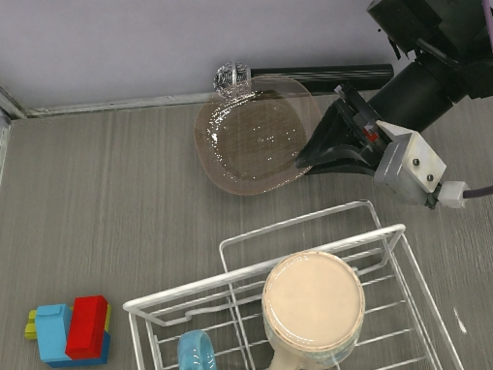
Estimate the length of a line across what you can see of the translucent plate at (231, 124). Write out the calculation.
Real size ≈ 14.5 cm
Edge pixels: (199, 158), (319, 110)
Size in pixels = sqrt((319 - 199)^2 + (158 - 110)^2) = 129 px
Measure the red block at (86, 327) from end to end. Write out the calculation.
Real size ≈ 6.6 cm
Edge pixels: (81, 359), (91, 296)
Size in pixels = sqrt((91 - 81)^2 + (359 - 296)^2) = 64 px
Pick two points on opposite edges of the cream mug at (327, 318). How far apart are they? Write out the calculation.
Real size ≈ 7.1 cm
Edge pixels: (263, 318), (362, 319)
Size in pixels = sqrt((362 - 263)^2 + (319 - 318)^2) = 99 px
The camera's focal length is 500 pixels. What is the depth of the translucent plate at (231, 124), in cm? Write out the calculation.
Distance from the camera = focal length * real size / size in pixels = 500 * 14.5 / 129 = 56.2 cm
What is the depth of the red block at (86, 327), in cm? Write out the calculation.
Distance from the camera = focal length * real size / size in pixels = 500 * 6.6 / 64 = 51.6 cm
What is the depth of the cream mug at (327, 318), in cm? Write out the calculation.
Distance from the camera = focal length * real size / size in pixels = 500 * 7.1 / 99 = 35.9 cm
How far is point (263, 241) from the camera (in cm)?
57.5
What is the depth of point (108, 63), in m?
0.65
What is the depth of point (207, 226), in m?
0.59
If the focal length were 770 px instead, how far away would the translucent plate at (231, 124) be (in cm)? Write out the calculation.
Distance from the camera = focal length * real size / size in pixels = 770 * 14.5 / 129 = 86.6 cm
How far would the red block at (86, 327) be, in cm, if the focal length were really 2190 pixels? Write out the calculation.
Distance from the camera = focal length * real size / size in pixels = 2190 * 6.6 / 64 = 225.8 cm
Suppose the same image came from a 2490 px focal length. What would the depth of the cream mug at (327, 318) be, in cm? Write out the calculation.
Distance from the camera = focal length * real size / size in pixels = 2490 * 7.1 / 99 = 178.6 cm
